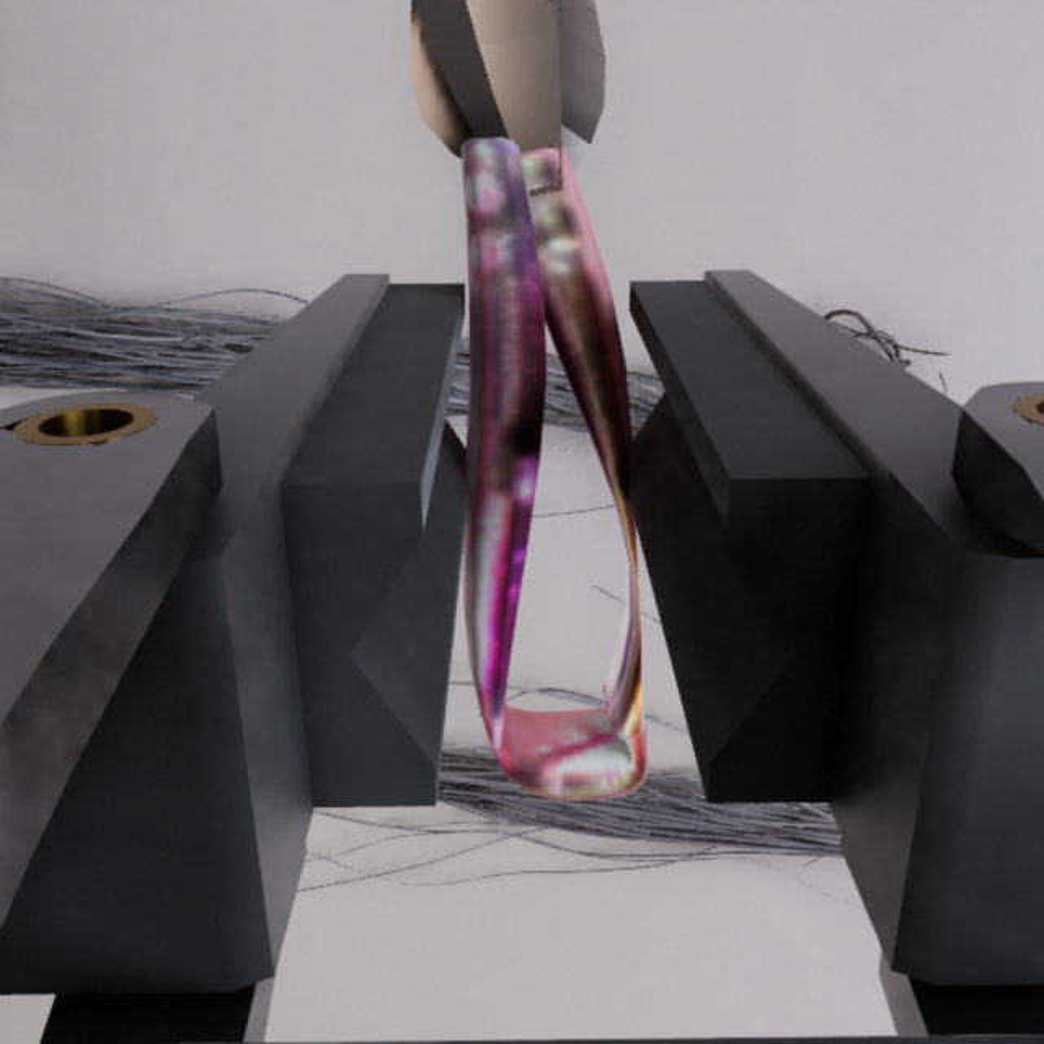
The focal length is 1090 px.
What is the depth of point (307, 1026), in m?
0.28
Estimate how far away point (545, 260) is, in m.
0.10
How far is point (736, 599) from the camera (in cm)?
7.2
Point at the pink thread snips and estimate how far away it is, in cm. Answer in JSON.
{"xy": [501, 95], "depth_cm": 9.6}
